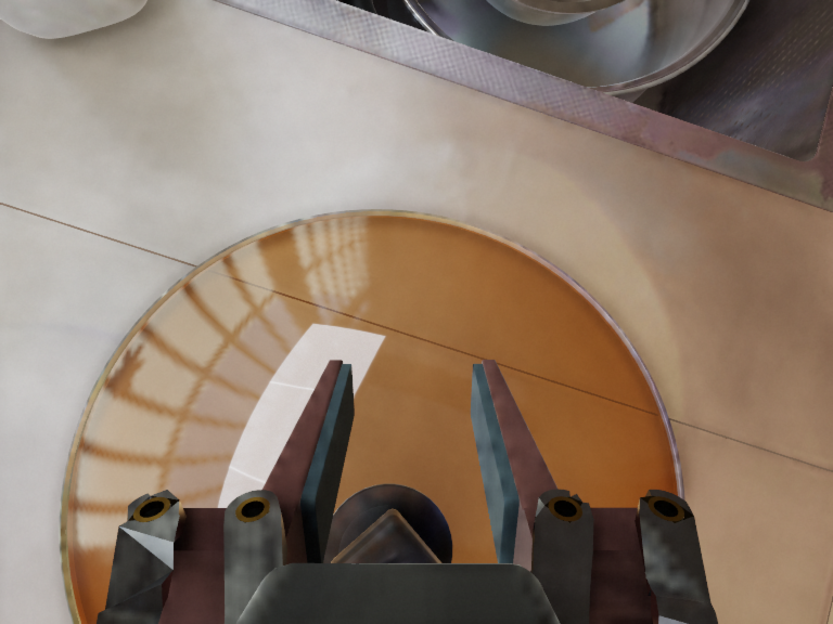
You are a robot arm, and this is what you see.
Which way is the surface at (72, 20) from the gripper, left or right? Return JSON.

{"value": "left"}

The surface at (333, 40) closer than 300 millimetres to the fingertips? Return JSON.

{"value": true}

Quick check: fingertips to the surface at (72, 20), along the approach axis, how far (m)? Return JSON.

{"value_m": 0.140}

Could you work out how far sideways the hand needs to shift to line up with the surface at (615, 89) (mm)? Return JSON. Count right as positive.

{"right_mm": 154}

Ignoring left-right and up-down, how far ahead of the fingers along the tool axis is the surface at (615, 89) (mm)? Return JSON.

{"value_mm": 266}

